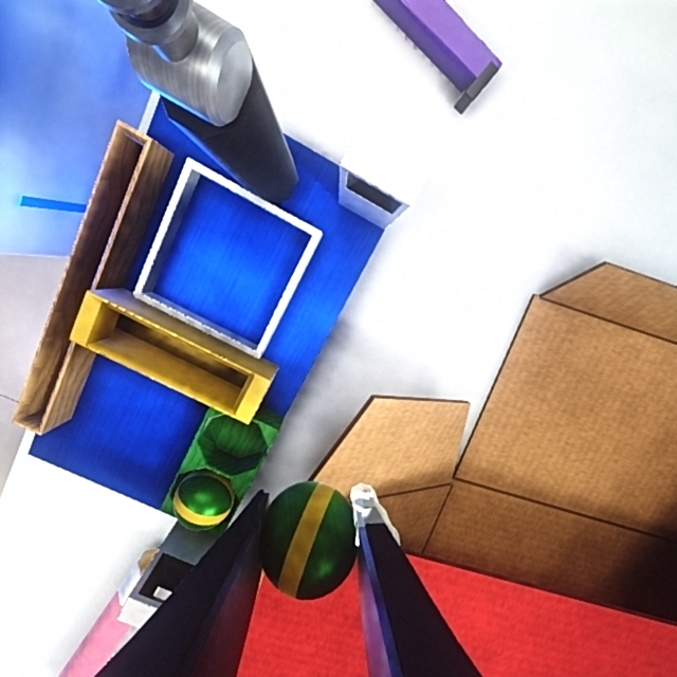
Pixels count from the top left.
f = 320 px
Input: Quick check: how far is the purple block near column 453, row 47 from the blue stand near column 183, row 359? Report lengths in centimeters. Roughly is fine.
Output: Approx. 19 centimeters.
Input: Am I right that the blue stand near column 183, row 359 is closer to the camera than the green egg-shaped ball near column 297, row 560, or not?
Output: No.
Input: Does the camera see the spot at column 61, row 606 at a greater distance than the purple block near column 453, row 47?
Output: Yes.
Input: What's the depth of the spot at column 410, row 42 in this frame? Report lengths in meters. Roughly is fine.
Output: Approx. 0.15 meters.
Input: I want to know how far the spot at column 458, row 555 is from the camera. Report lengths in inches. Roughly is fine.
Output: Approx. 8 inches.
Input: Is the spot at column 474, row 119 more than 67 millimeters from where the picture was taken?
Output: Yes.
